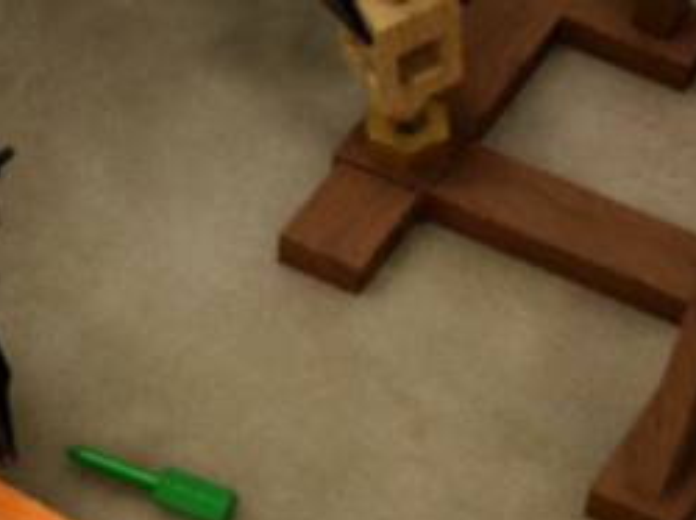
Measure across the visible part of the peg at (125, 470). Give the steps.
Real span ≈ 6.7 cm
Edge pixels: (67, 448), (233, 512)
Span in the image = √((233 - 67)² + (512 - 448)²) = 178 px
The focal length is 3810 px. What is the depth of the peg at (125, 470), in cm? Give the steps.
Distance = focal length · real span / span in the image = 3810 · 6.7 / 178 = 143.4 cm
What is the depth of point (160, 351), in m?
1.44
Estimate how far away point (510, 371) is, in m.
1.45
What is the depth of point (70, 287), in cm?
146.4
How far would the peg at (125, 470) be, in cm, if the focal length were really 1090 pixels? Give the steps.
Distance = focal length · real span / span in the image = 1090 · 6.7 / 178 = 41.0 cm
